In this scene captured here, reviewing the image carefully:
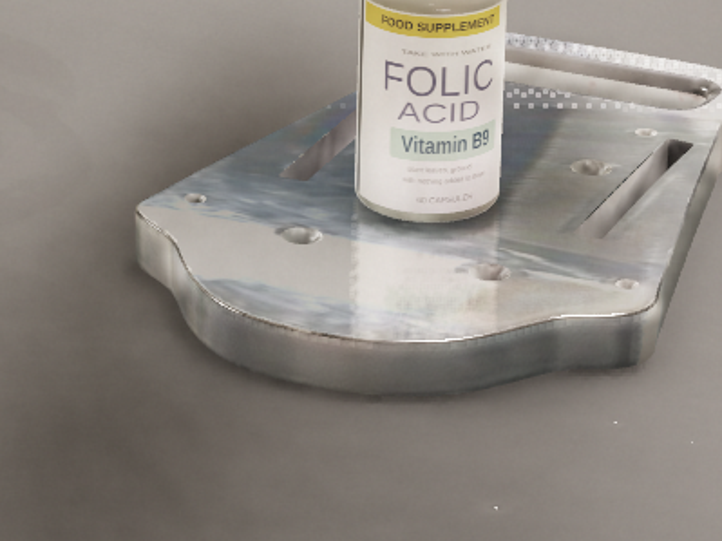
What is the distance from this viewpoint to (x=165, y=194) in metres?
1.52

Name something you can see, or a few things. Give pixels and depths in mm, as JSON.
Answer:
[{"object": "silver metal plate", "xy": [612, 237], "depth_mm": 1494}, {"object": "white bottle", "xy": [458, 73], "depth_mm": 1477}]

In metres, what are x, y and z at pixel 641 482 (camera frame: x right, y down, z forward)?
(0.088, 0.067, 1.369)

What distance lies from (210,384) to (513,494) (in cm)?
12.2

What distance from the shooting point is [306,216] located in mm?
1505

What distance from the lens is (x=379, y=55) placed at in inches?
58.29

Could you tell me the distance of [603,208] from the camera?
1.52m

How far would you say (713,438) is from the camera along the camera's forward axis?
1.40m

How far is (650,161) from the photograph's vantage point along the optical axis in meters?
1.56

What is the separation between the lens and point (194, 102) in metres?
1.65

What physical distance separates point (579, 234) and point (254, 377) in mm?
141

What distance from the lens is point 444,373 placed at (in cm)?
141.9

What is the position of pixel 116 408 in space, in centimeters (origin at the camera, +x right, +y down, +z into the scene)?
(-7.9, 4.5, 140.8)
